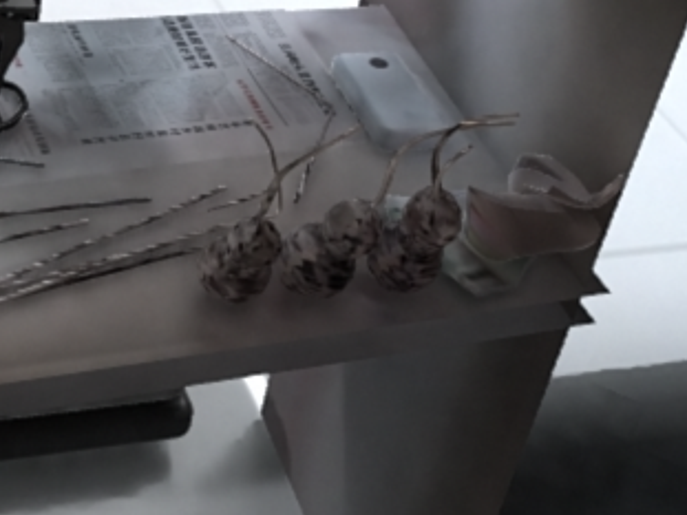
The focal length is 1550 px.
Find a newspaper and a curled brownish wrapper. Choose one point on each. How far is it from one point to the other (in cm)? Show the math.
Newspaper: at (76, 69), depth ~ 163.4 cm
Curled brownish wrapper: at (537, 224), depth ~ 137.9 cm
Offset in the image plane ~ 44.4 cm
Depth offset = 163.4 - 137.9 = 25.5 cm
Distance = sqrt(offset in the image plane**2 + depth offset**2) = sqrt(44.4**2 + 25.5**2) = 51.2 cm
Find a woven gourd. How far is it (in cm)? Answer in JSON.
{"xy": [400, 272], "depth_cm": 136.1}
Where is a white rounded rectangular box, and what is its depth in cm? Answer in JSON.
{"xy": [394, 87], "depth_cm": 163.1}
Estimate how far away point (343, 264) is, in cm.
134.4
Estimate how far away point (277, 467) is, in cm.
222.6
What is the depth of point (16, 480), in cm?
214.8
